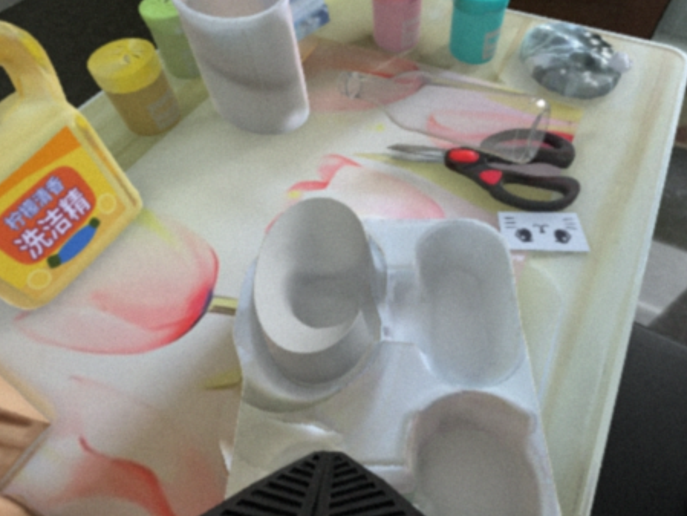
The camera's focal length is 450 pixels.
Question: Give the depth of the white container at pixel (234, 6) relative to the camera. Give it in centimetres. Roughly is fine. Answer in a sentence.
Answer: In this image, the depth of the white container at pixel (234, 6) is roughly 46 cm.

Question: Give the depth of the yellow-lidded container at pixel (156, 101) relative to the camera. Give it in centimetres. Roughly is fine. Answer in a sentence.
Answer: In this image, the depth of the yellow-lidded container at pixel (156, 101) is roughly 46 cm.

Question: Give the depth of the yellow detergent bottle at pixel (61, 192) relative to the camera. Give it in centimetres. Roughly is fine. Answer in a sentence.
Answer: In this image, the depth of the yellow detergent bottle at pixel (61, 192) is roughly 35 cm.

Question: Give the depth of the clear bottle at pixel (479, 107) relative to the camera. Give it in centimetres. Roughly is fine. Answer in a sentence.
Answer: In this image, the depth of the clear bottle at pixel (479, 107) is roughly 37 cm.

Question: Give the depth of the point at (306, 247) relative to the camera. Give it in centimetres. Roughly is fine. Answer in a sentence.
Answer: In this image, the depth of the point at (306, 247) is roughly 31 cm.

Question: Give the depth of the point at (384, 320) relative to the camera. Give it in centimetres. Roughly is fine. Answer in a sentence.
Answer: In this image, the depth of the point at (384, 320) is roughly 34 cm.

